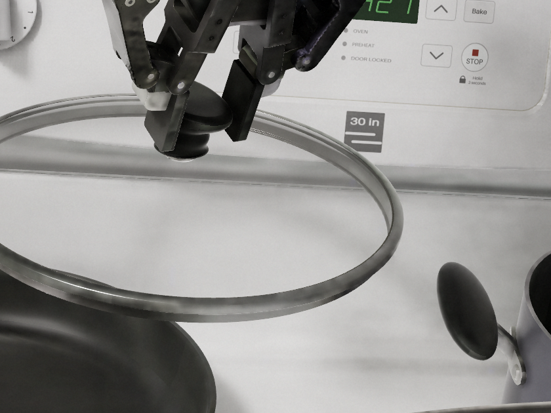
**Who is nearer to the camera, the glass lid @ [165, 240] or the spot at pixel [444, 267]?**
The glass lid @ [165, 240] is the nearer one.

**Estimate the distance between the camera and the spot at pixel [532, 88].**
About 87.9 centimetres.

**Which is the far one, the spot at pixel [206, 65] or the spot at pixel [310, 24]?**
The spot at pixel [206, 65] is deeper.

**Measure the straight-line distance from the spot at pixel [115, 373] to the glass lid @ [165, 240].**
approx 23.7 centimetres

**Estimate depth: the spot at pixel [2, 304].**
Roughly 86.9 centimetres from the viewpoint.

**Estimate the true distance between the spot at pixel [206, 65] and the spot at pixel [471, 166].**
About 18.2 centimetres.

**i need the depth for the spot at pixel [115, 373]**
Roughly 83.8 centimetres from the viewpoint.

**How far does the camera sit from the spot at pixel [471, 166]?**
About 88.0 centimetres.

